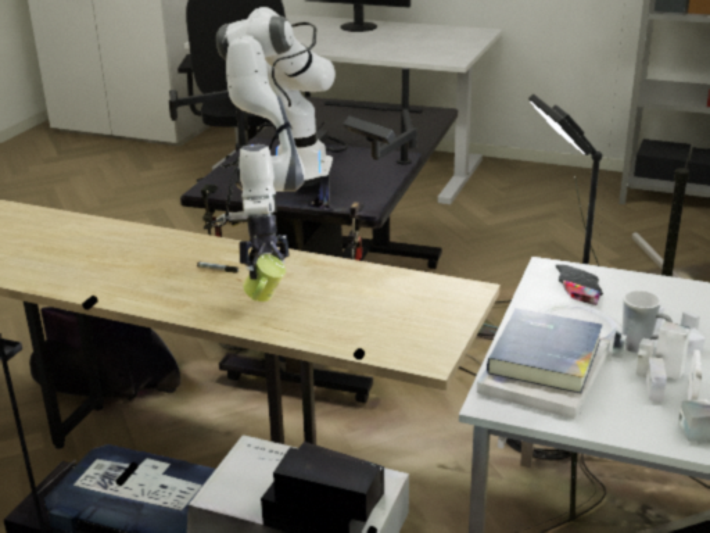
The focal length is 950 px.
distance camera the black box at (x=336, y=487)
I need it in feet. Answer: 6.2 ft
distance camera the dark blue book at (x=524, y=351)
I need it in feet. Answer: 7.1 ft
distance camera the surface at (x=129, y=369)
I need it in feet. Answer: 10.9 ft
